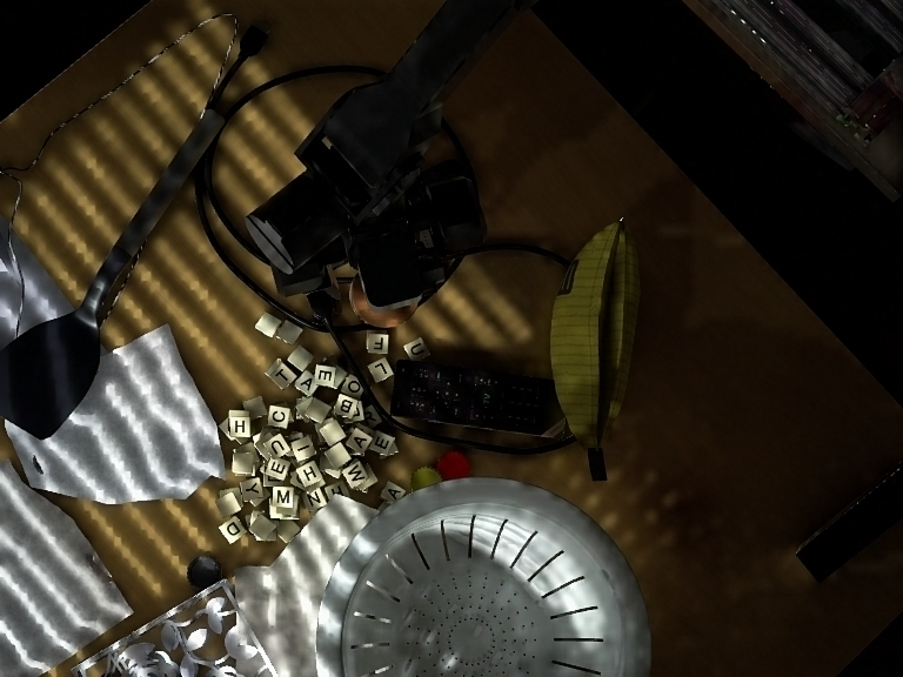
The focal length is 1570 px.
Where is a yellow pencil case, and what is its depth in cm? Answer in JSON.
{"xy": [586, 333], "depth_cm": 142.5}
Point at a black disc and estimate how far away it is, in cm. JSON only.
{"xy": [196, 577], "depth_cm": 141.5}
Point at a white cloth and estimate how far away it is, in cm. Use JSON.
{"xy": [147, 429], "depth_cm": 143.2}
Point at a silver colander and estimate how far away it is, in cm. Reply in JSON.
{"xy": [487, 611], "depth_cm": 139.7}
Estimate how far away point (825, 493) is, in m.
1.47
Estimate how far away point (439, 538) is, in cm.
137.5
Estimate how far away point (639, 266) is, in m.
1.50
